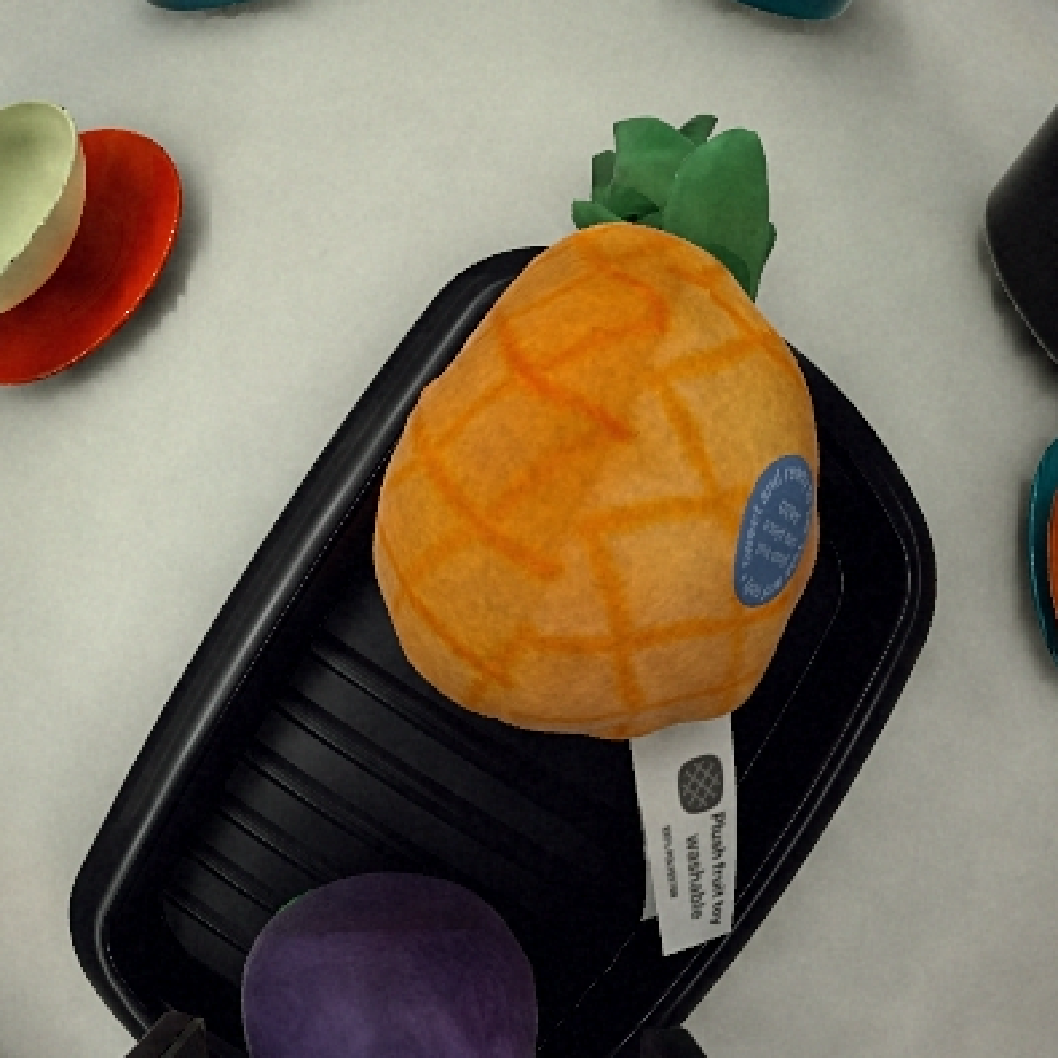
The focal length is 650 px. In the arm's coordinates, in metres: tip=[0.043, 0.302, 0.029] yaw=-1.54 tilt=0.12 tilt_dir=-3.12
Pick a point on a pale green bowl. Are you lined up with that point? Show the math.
Pale green bowl: pixel (1, 175)
Going straight down, the gripper lands at: (432, 935)
Offset right in the picture ≈ -0.150 m
Offset up in the picture ≈ 0.237 m
Picture right, in the arm's axes = (cos(yaw), sin(yaw)) = (cos(-1.54), sin(-1.54)) = (0.031, -1.000)
Picture up, in the arm's axes = (-sin(yaw), cos(yaw)) = (1.000, 0.031)
Move = offset right × picture right + offset up × picture up = -0.150 × (0.031, -1.000) + 0.237 × (1.000, 0.031) = (0.232, 0.157) m
Goal = tip + move = (0.043, 0.302) + (0.232, 0.157) = (0.275, 0.459) m
Distance to move = √(0.232² + 0.157²) = 0.280 m
Lined up (within 0.02 m)? 0.280 ≥ 0.02, so no
